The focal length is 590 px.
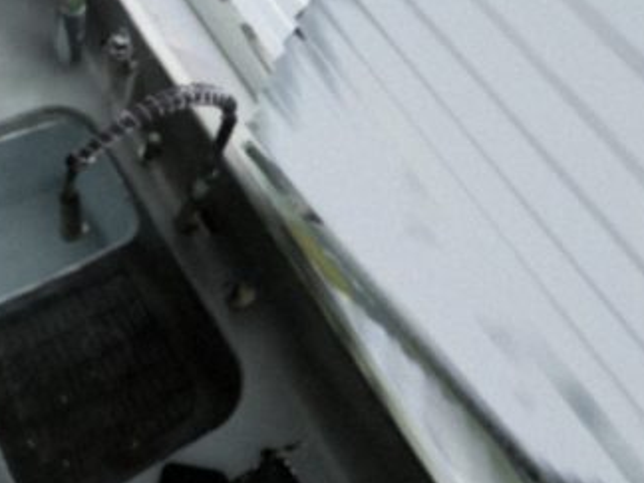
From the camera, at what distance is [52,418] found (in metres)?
1.042

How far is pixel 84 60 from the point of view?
3.675 feet

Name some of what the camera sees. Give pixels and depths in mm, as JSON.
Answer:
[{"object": "soap bottle", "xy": [122, 78], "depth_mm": 1013}]

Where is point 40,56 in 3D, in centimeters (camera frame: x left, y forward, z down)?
(57.5, 108.3, -37.9)

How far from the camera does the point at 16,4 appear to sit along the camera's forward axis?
1.108m

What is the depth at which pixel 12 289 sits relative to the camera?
3.586 feet

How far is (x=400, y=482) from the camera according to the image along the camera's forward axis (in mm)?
1008

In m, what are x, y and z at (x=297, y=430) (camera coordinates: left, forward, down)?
(0.056, 1.004, 0.310)

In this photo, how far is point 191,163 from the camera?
1.118 m

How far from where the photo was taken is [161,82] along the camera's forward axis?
107.1cm

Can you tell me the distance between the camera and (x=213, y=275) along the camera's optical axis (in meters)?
1.050
